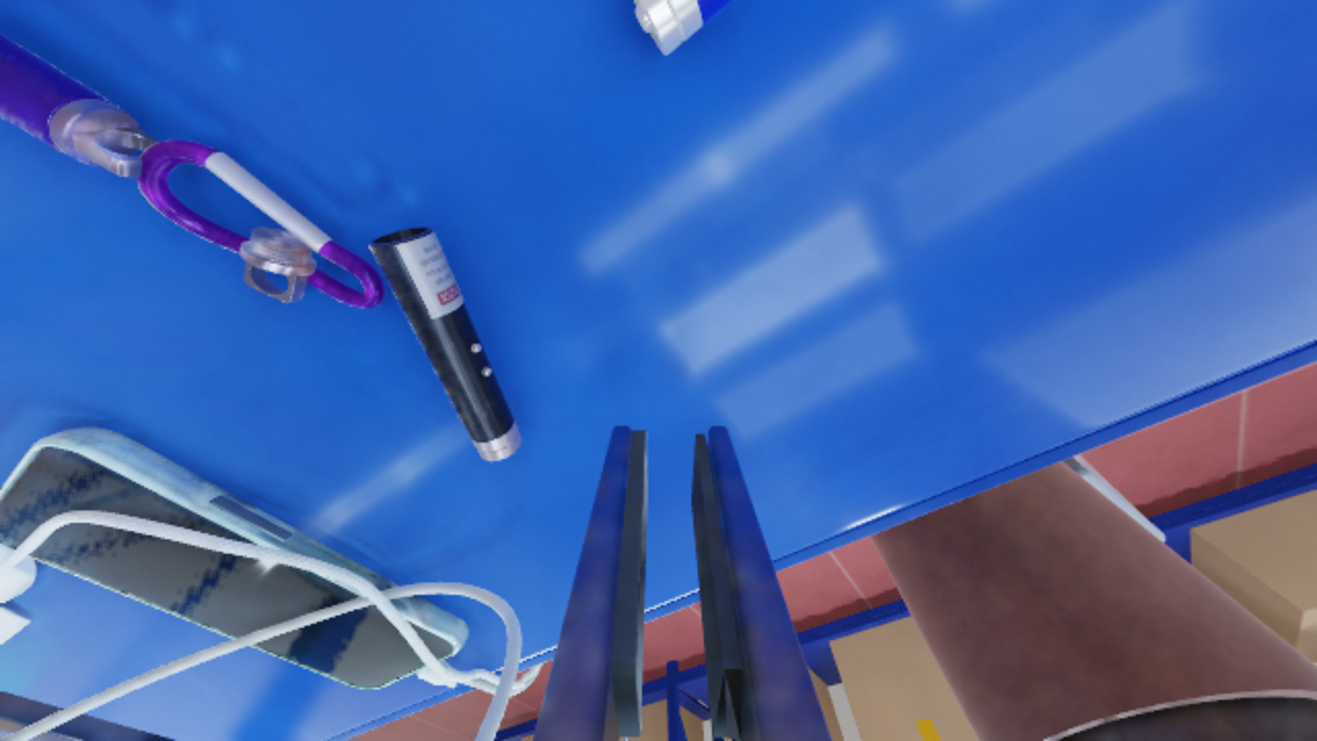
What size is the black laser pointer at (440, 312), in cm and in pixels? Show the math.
True span ≈ 6.3 cm
Endpoints: (397, 231), (514, 452)
Apparent span = √((514 − 397)² + (452 − 231)²) = 250 px
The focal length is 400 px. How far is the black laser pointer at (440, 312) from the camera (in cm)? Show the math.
Distance from the camera = focal length × true span / apparent span = 400 × 6.3 / 250 = 10.1 cm
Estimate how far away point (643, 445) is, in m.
0.077
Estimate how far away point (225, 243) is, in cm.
9.0
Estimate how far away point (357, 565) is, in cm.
15.3
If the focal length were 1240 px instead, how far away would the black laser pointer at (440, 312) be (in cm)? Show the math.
Distance from the camera = focal length × true span / apparent span = 1240 × 6.3 / 250 = 31.2 cm
